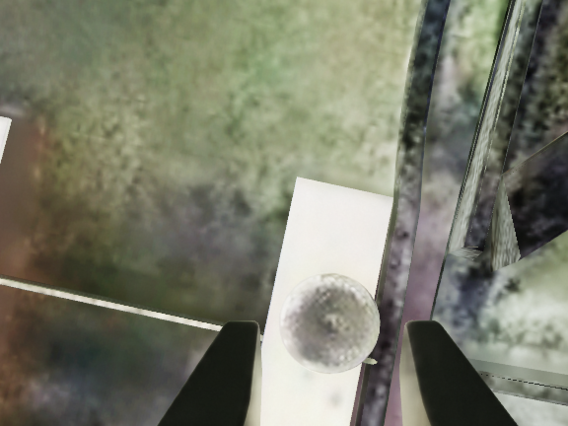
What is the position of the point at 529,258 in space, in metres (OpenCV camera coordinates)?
(0.044, 0.008, 0.125)

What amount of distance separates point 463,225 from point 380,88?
0.090ft

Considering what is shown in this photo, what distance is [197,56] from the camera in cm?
11.9

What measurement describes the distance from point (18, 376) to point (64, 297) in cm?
2.1

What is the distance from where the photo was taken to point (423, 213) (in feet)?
0.394

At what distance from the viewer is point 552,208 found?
11.1 cm

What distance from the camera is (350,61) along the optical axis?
0.379ft

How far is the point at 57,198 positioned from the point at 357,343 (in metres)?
0.060

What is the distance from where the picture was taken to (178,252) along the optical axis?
12.5 centimetres

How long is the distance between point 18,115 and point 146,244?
0.032 m

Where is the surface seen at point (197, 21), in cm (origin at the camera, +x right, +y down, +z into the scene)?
(-1.4, -3.2, 11.7)

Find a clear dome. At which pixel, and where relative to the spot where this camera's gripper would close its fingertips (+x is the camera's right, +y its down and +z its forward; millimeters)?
(344,324), offset (3, -1, 15)

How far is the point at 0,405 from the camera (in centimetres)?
12.4

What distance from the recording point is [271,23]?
115 millimetres

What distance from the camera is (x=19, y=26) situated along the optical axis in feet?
0.398
